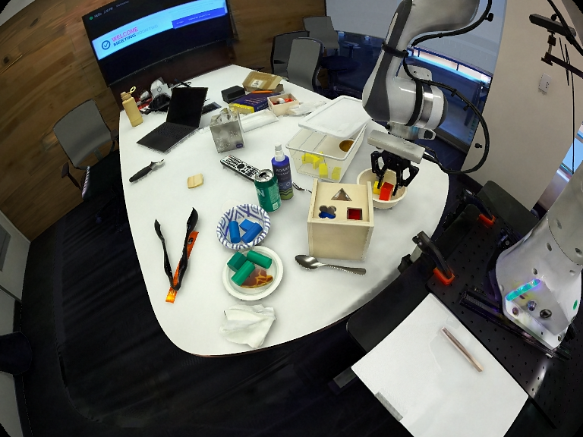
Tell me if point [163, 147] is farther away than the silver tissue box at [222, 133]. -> Yes.
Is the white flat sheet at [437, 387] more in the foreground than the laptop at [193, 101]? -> Yes.
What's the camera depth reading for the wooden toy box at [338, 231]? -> 51.2 centimetres.
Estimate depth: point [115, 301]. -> 134.7 centimetres.
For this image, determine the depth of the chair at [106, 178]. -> 153.2 centimetres.
